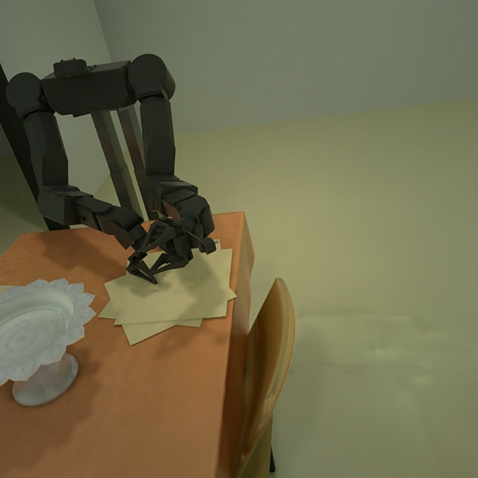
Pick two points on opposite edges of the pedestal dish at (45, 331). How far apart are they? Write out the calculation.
Actual size ≈ 25.5 cm
Opposite edges: (48, 282), (48, 402)
Size in pixels = 402 - 282 = 120 px
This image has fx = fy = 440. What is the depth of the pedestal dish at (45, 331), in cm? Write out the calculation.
Depth = focal length · actual size / size in pixels = 440 · 25.5 / 120 = 93.5 cm
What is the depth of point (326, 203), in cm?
291.2
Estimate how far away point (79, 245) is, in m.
1.451
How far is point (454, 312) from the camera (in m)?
1.961
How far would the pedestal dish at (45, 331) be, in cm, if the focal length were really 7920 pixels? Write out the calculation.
Depth = focal length · actual size / size in pixels = 7920 · 25.5 / 120 = 1683.0 cm
